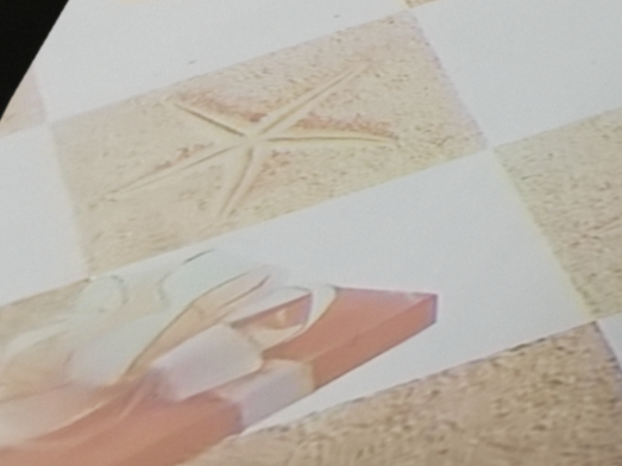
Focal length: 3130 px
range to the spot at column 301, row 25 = 568 millimeters.
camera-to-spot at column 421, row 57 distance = 541 millimeters.
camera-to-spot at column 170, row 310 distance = 483 millimeters.
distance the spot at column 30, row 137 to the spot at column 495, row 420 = 154 millimeters.
